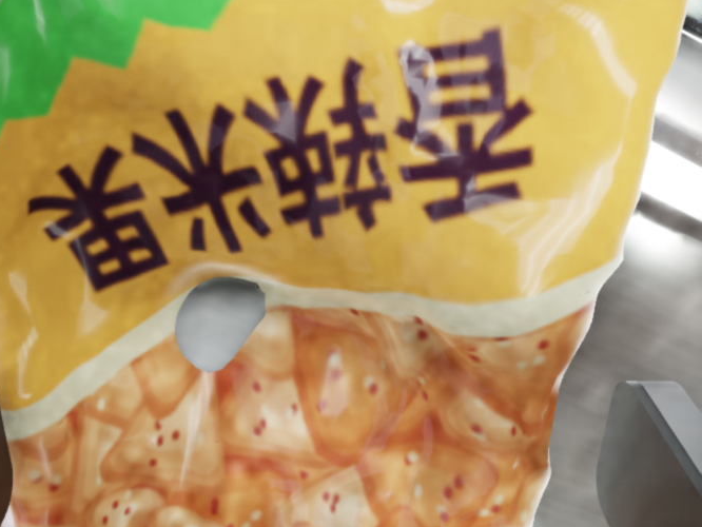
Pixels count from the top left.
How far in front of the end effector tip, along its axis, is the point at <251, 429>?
Looks like 1 centimeter.

